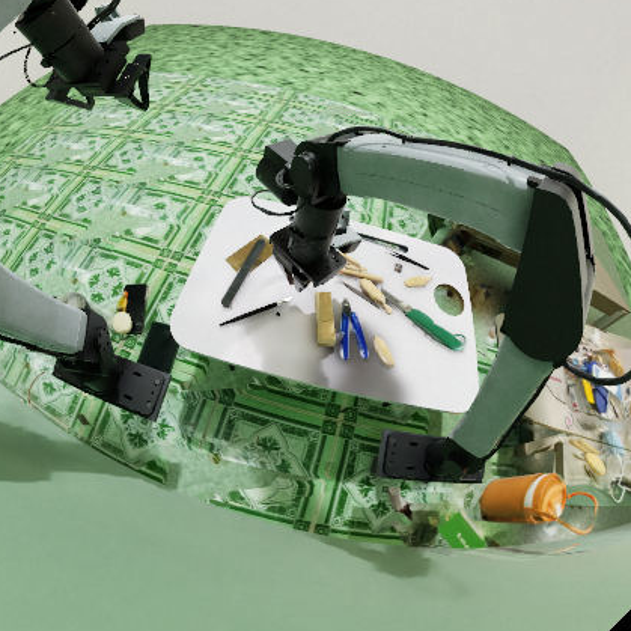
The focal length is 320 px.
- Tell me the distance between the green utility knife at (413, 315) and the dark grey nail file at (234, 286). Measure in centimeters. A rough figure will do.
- About 34 cm.
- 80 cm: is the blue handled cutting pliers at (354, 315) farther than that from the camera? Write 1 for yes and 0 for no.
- 0
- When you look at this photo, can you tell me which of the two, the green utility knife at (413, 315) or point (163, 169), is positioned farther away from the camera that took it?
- Point (163, 169).
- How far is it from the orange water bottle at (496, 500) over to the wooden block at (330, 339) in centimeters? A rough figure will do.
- About 56 cm.
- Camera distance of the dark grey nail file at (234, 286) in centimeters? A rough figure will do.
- About 55 cm.
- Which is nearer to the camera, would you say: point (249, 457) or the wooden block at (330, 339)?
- The wooden block at (330, 339).
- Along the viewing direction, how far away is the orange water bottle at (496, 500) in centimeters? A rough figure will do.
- About 57 cm.
